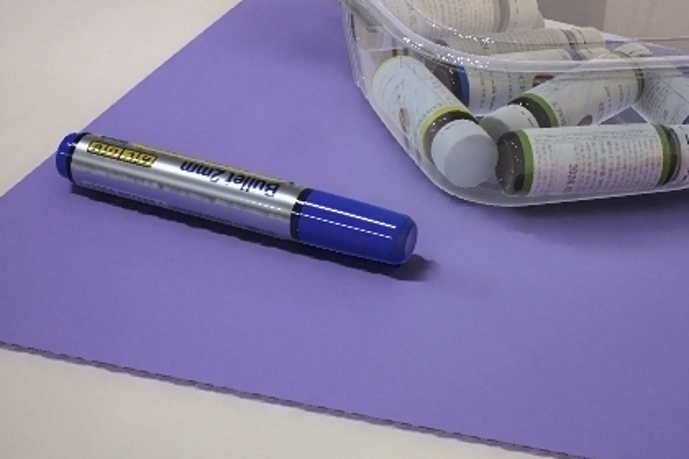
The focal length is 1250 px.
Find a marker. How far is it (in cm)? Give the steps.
Pixel: (169, 171)
Endpoints: (175, 211), (189, 157)
Size in the image = sqrt((189 - 175)^2 + (211 - 157)^2) = 56 px
True size: about 1.8 cm
Depth = focal length * true size / size in the image = 1250 * 1.8 / 56 = 40.2 cm
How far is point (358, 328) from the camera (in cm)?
37.1
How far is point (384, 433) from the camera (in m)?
0.332
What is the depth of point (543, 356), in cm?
36.6
